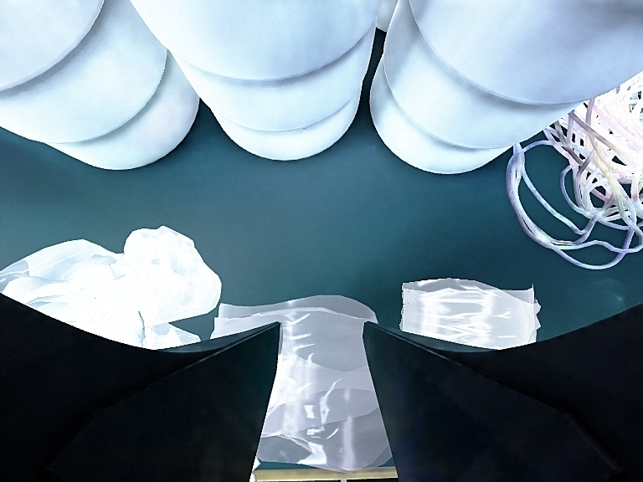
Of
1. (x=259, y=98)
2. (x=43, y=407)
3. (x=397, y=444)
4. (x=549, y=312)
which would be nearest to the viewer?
(x=43, y=407)

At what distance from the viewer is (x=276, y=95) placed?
0.100m

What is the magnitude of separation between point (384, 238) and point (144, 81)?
0.177 metres

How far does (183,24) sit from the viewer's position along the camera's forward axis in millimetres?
72

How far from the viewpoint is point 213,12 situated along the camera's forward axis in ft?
0.218

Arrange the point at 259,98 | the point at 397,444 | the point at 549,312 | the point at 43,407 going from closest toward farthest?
the point at 43,407, the point at 397,444, the point at 259,98, the point at 549,312

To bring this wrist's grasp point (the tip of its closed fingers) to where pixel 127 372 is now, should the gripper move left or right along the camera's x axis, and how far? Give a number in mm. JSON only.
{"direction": "left", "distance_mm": 25}

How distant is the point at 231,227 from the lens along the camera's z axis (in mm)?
157

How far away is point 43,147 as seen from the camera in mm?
161

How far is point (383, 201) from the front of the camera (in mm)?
159

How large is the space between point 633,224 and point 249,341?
0.860 feet

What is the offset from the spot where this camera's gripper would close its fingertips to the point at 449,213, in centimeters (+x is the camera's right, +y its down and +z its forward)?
(9.6, -6.6, 5.0)

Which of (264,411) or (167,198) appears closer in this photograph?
(264,411)

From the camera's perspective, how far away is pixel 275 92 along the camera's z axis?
0.099m

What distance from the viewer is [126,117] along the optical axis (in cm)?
12.3

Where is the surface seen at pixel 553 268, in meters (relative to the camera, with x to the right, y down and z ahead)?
(0.172, 0.020, 0.155)

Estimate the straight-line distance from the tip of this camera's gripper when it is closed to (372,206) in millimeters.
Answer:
95

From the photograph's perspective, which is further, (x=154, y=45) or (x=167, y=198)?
(x=167, y=198)

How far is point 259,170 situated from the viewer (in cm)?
16.1

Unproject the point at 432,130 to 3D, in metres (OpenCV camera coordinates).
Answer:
(0.065, -0.065, 0.123)

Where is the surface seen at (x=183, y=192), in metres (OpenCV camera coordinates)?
(-0.104, -0.036, 0.159)

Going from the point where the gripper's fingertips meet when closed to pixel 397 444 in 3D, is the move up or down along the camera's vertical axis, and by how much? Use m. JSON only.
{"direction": "down", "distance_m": 0.018}

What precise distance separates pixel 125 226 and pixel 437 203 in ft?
0.769

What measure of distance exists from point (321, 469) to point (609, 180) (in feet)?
0.946

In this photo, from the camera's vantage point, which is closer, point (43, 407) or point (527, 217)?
point (43, 407)

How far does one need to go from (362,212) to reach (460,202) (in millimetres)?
75

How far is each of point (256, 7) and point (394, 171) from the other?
4.89 inches
